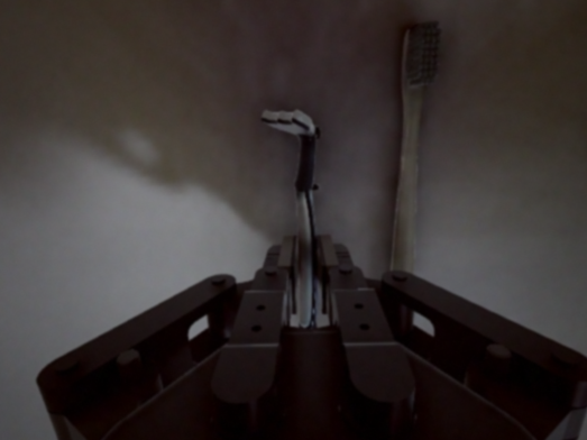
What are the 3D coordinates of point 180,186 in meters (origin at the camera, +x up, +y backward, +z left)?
(0.017, -0.168, 0.058)

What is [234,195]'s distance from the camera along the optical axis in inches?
6.66

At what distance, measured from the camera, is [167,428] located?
6.2 centimetres

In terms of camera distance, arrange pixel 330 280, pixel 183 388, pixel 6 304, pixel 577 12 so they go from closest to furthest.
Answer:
pixel 183 388 → pixel 330 280 → pixel 577 12 → pixel 6 304

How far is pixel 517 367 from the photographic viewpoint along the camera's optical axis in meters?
0.076

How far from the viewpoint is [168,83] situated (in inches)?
6.02

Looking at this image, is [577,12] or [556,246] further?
[556,246]

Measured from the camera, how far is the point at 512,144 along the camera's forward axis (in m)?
0.157

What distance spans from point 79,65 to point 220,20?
6.9 cm

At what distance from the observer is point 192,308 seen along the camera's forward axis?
0.099 m

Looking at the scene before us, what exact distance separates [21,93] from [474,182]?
22.4cm

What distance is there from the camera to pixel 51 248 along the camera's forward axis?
0.182 m

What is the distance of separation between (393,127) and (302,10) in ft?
0.215

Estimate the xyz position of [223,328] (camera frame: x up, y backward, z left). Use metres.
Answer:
(-0.038, -0.113, 0.024)

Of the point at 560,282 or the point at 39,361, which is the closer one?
the point at 560,282

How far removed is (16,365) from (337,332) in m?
0.234

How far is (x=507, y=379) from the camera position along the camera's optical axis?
77mm
